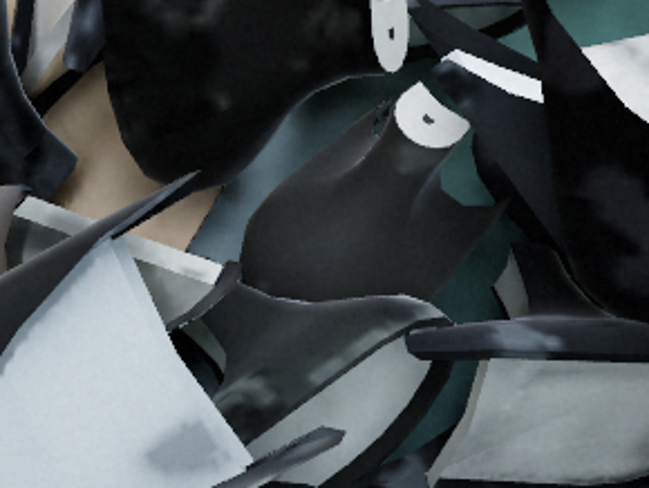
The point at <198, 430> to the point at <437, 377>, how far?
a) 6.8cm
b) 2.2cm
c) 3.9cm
a
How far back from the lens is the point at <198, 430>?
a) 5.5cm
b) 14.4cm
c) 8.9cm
b
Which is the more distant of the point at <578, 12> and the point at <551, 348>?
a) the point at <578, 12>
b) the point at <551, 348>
a
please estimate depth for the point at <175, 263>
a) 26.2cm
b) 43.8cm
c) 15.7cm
c
